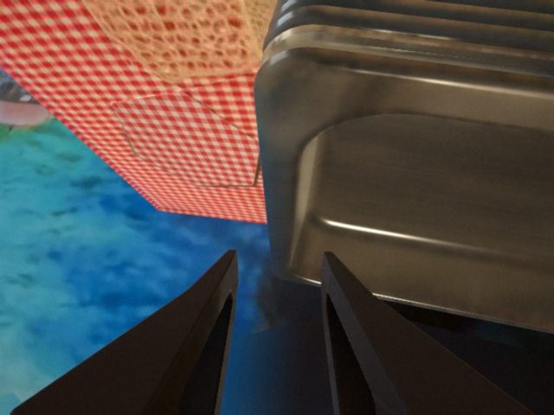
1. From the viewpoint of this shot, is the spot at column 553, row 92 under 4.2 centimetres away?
no
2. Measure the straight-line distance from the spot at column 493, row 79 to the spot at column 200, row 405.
11.3 centimetres
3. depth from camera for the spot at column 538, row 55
7.6 centimetres
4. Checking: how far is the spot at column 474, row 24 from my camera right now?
8.0 centimetres
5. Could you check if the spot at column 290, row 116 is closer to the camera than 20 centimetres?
yes
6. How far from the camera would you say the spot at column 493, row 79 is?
7.4 centimetres
